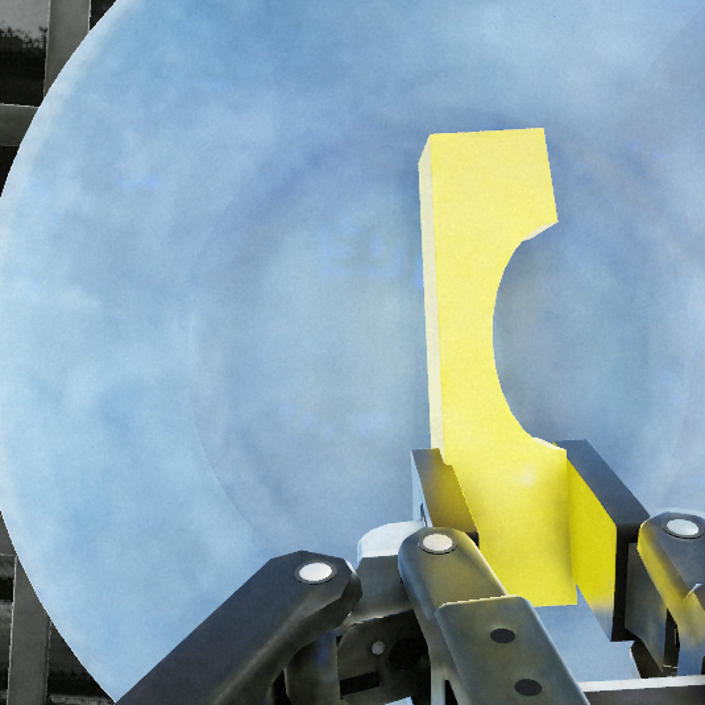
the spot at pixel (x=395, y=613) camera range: 12 cm.
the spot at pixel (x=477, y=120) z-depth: 20 cm.
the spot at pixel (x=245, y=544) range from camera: 19 cm.
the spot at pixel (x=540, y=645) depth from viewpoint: 9 cm.
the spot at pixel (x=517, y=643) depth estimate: 9 cm.
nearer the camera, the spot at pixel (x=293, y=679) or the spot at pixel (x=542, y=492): The spot at pixel (x=293, y=679).
